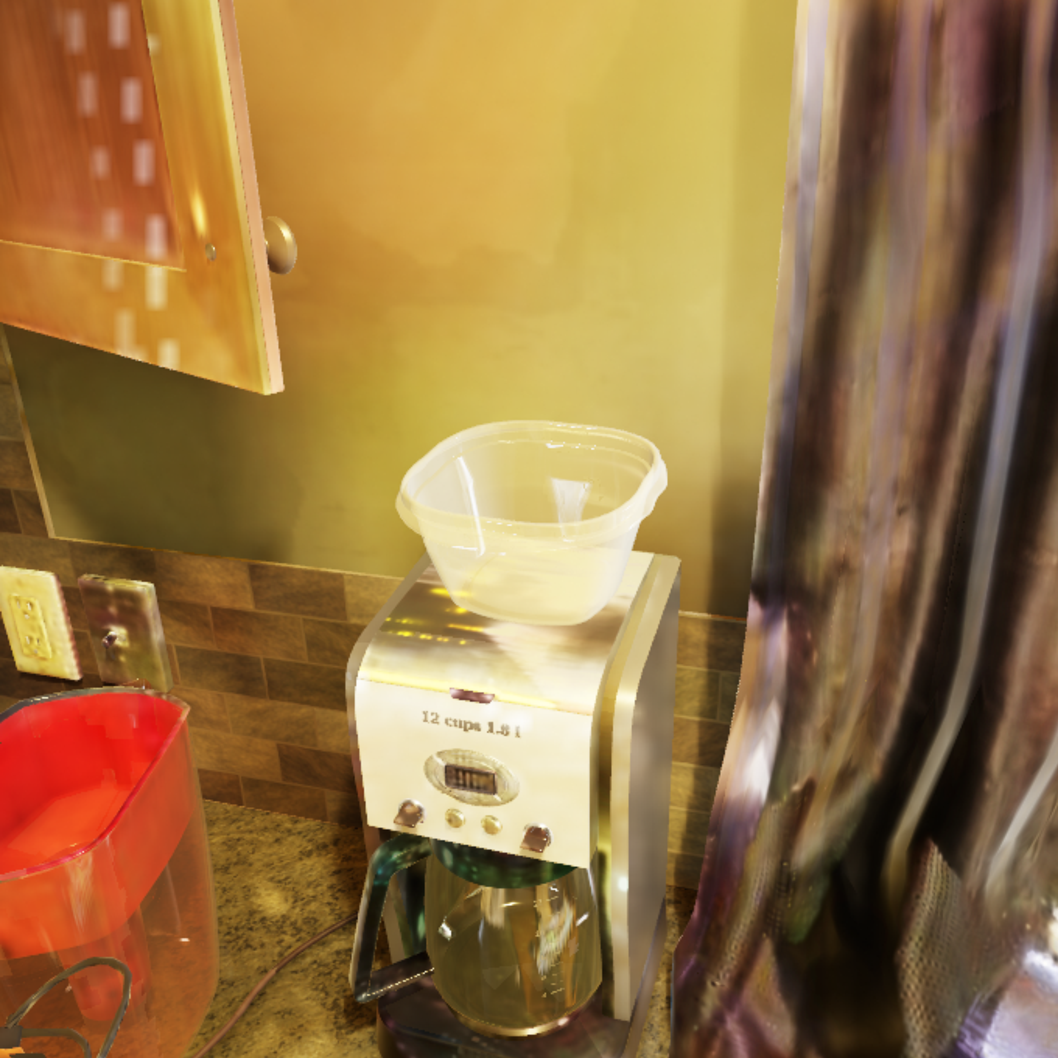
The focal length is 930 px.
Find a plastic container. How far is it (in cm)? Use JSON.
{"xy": [574, 487], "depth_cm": 67.6}
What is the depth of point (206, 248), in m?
0.479
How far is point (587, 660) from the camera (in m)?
0.567
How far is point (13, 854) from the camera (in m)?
0.672
